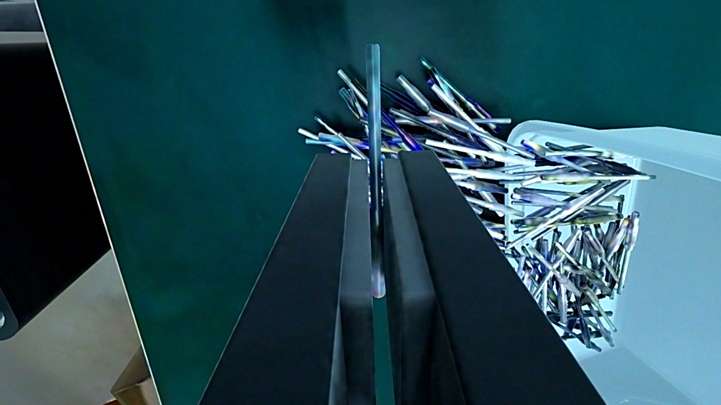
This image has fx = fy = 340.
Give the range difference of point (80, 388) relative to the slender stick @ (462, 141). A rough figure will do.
126 centimetres

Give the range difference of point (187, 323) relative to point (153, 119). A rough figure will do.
6 centimetres

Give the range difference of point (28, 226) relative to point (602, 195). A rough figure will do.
4 centimetres

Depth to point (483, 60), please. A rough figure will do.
15 centimetres

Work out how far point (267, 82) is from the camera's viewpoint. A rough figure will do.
15 centimetres

